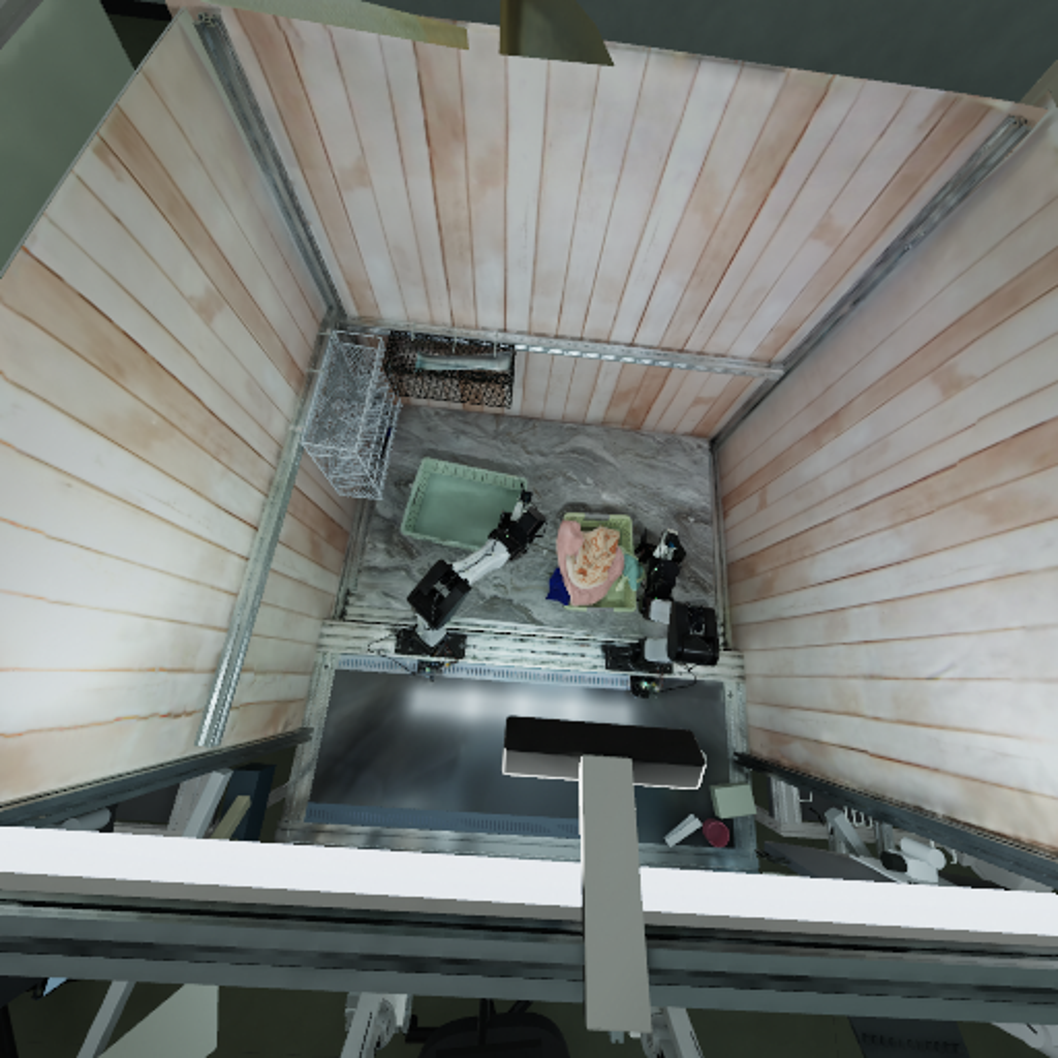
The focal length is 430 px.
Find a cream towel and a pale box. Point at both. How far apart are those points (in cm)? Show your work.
Cream towel: pixel (596, 556), depth ~ 125.1 cm
Pale box: pixel (738, 798), depth ~ 113.9 cm
Difference in the image plane ~ 72.8 cm
Depth difference = 125.1 - 113.9 = 11.2 cm
Total distance = sqrt(difference in the image plane**2 + depth difference**2) = sqrt(72.8**2 + 11.2**2) = 73.7 cm
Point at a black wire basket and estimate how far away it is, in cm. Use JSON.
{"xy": [455, 372], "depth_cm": 109.5}
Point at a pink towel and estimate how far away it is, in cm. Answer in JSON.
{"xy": [569, 532], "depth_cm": 125.8}
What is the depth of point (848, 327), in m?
0.978
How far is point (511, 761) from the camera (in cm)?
34.5
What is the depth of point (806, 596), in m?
1.061
